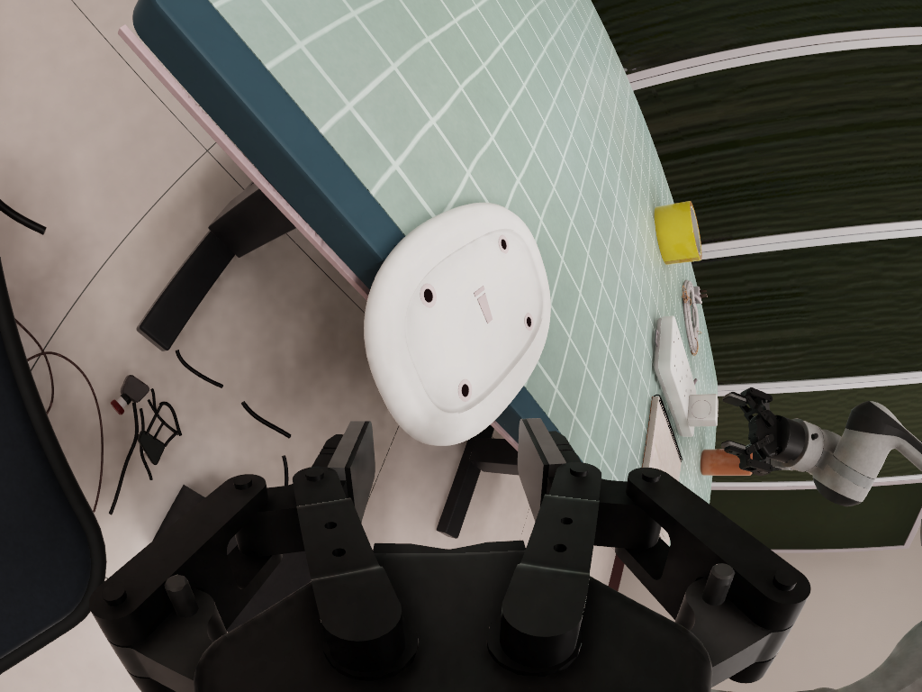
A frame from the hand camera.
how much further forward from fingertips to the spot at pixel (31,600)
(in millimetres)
About 26 mm.
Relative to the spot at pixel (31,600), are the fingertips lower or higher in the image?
Higher.
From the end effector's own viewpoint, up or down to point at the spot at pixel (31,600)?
Down.
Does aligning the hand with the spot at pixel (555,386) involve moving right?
Yes.
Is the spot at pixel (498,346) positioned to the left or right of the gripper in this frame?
Right.
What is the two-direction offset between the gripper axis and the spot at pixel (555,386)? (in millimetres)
80 mm right / 31 mm down.
